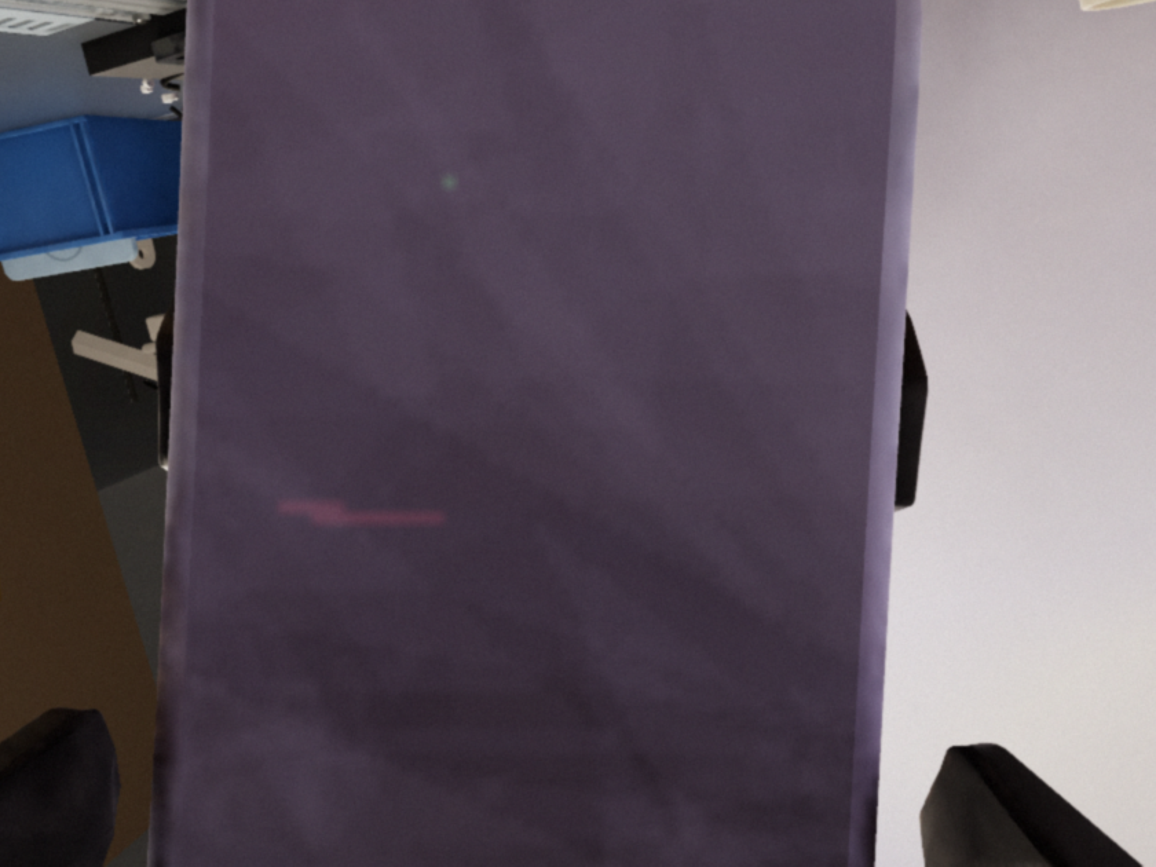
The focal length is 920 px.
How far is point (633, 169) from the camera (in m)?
0.09
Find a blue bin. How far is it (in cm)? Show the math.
Location: (7, 183)
Opposite edges: (22, 128), (42, 252)
Size in pixels = √((42 − 22)² + (252 − 128)²) = 126 px
True size ≈ 10.8 cm
Distance from the camera = focal length × true size ÷ size in pixels = 920 × 10.8 ÷ 126 = 78.9 cm
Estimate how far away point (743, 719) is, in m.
0.09
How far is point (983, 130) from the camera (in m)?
0.64
